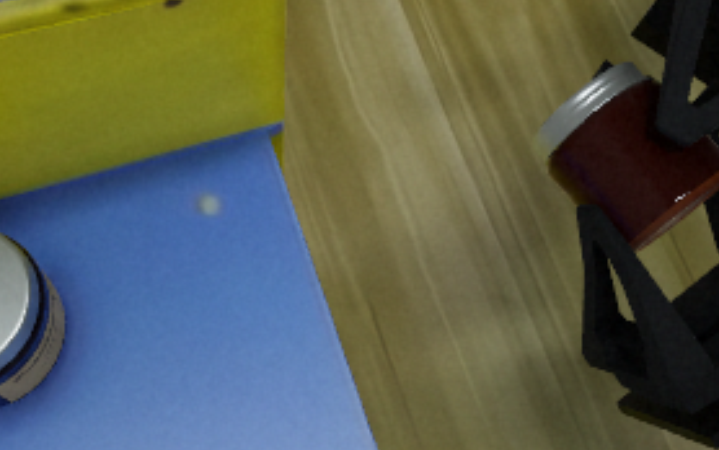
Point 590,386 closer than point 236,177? no
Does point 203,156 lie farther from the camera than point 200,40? yes
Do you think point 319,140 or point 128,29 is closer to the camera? It's point 128,29.
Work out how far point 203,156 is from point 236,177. Roughly 0.018 metres in a straight line.
